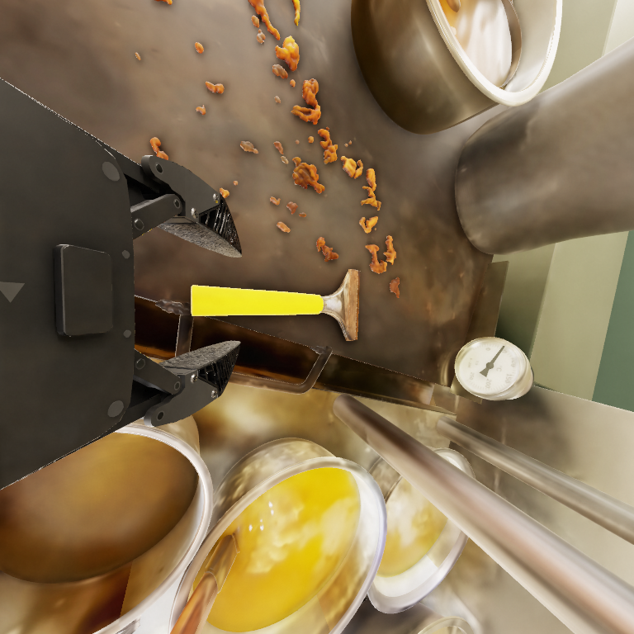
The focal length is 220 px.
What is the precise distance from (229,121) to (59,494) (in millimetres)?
364

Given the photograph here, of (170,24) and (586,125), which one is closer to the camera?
(170,24)

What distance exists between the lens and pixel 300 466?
21.8cm

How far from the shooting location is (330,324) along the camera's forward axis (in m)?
0.31

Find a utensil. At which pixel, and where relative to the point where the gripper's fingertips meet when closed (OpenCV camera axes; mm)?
[192, 608], offset (-30, 245, -21)

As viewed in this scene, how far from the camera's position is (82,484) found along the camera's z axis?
0.18m

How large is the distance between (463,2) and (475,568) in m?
0.94

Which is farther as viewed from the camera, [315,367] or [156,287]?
[315,367]

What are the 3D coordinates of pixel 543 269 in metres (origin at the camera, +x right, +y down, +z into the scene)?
(0.508, -0.106, 0.503)

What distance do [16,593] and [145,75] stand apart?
42.4 centimetres

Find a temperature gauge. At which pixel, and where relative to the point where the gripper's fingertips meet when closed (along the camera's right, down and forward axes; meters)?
(503, 361), offset (0.330, 0.079, 0.118)

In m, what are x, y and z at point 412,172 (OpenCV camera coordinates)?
(0.149, -0.225, 0.351)

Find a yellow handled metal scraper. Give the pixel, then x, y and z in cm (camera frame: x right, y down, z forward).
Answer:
[207, 298], at (-10.0, -1.7, 20.4)

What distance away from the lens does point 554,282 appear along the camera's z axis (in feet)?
1.65

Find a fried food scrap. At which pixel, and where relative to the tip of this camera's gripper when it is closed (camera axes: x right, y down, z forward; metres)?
(305, 172), offset (0.053, -0.157, 0.070)

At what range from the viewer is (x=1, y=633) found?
145 mm

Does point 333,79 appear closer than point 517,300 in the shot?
Yes

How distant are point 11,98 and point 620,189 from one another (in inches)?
18.47

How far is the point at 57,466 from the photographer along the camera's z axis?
6.74 inches

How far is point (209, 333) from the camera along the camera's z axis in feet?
0.98

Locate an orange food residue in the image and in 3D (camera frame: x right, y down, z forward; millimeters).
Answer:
[309, 115], at (-8, -239, 267)

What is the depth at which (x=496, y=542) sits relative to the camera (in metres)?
0.15

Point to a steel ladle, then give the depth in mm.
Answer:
(507, 4), 299 mm
